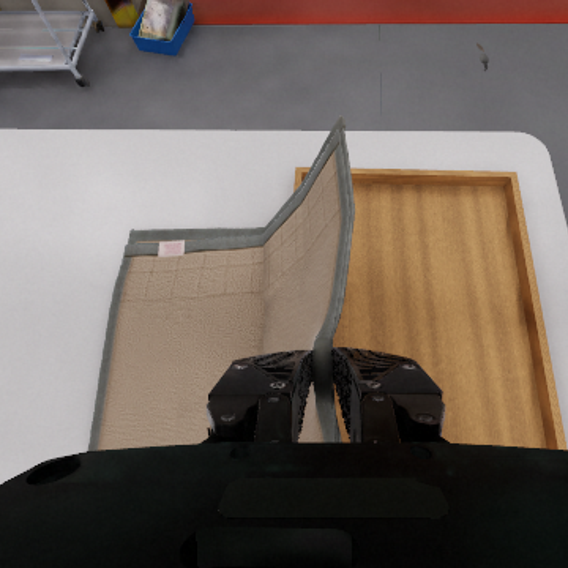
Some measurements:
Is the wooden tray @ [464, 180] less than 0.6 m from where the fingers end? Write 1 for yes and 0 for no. 1
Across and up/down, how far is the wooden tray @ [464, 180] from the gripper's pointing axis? right 0.171 m; up 0.143 m
